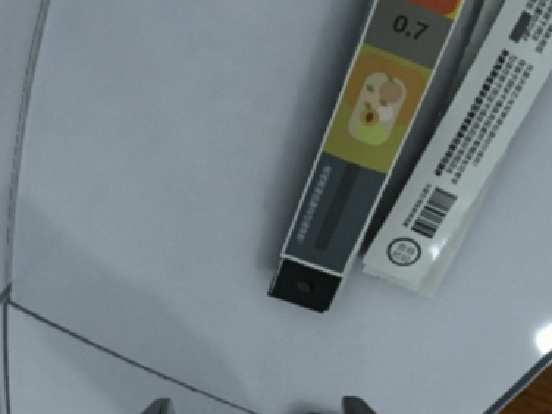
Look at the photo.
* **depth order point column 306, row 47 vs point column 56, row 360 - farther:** Point column 56, row 360
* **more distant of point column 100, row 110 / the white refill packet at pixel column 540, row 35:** Point column 100, row 110
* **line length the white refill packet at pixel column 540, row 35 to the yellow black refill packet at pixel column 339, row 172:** 3.4 inches
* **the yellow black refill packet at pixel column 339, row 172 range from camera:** 6.5 inches
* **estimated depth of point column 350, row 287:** 8.1 inches
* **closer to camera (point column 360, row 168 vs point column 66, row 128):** Point column 360, row 168
